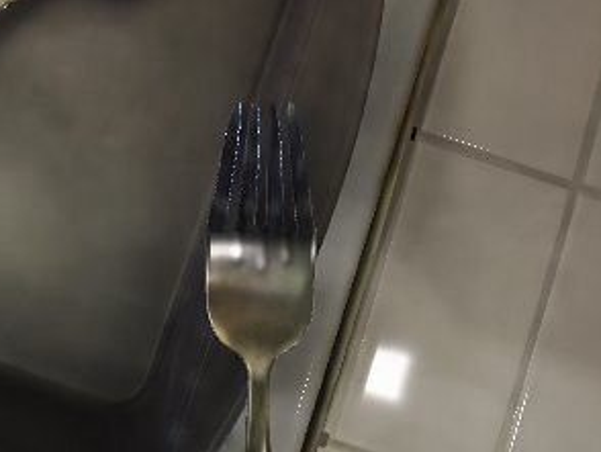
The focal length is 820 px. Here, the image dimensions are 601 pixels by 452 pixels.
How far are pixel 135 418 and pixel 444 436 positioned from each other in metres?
0.107

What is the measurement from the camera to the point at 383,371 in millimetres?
294

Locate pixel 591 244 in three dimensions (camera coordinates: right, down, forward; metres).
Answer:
(0.101, 0.005, 0.300)

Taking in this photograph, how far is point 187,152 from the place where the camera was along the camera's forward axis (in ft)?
0.892

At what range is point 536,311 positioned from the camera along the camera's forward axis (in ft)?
0.979

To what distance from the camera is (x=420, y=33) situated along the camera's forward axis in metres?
0.307

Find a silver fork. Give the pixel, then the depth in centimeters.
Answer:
(264, 295), 19.0 centimeters

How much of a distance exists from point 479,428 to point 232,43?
0.156 metres

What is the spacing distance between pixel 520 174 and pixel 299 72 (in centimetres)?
10.8

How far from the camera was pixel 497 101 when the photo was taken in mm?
298

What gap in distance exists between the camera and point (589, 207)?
30.0 centimetres

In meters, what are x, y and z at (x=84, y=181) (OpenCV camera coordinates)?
(-0.072, -0.015, 0.269)

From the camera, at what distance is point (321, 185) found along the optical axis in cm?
22.6

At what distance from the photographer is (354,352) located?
0.293m

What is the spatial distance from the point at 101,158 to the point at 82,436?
87mm
